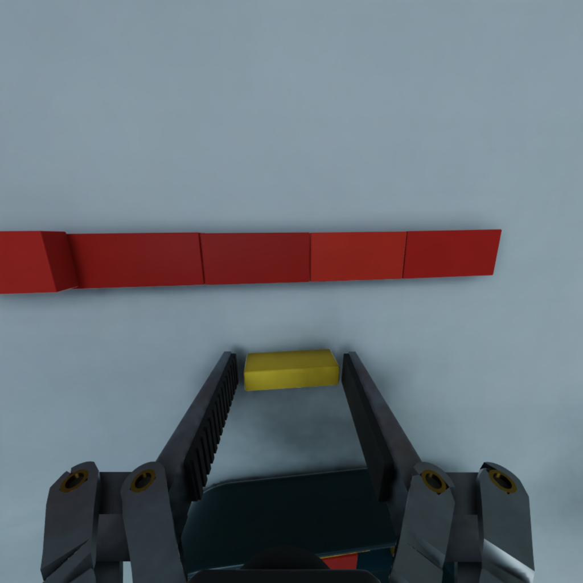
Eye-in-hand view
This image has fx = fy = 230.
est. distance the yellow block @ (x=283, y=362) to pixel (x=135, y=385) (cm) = 9.8
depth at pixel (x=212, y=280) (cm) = 12.3
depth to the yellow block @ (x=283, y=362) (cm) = 13.8
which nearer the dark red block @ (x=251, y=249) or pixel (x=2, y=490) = dark red block @ (x=251, y=249)
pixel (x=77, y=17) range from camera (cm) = 10.3
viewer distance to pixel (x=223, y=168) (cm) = 12.3
